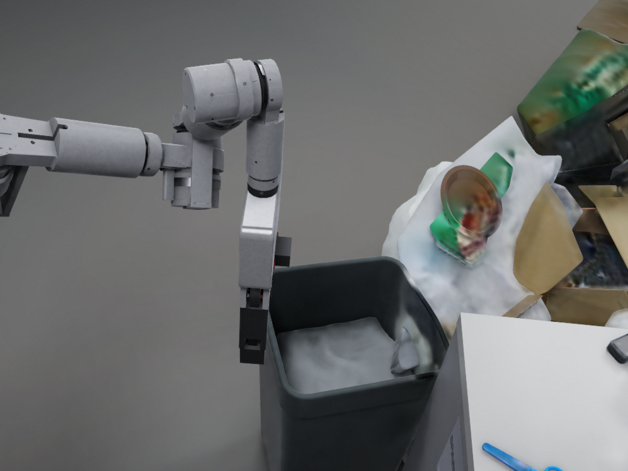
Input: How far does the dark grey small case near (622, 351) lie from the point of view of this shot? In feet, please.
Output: approximately 4 feet
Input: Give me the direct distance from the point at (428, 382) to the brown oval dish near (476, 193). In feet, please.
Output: approximately 2 feet
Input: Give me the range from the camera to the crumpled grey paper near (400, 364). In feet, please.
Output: approximately 5 feet
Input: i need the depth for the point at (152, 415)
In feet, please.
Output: approximately 6 feet
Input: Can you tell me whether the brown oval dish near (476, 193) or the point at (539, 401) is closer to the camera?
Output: the point at (539, 401)
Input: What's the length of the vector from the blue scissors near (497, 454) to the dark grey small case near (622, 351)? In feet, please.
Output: approximately 1 foot
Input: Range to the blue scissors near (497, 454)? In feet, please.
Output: approximately 3 feet
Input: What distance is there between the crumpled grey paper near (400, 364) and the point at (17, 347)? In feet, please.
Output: approximately 4 feet
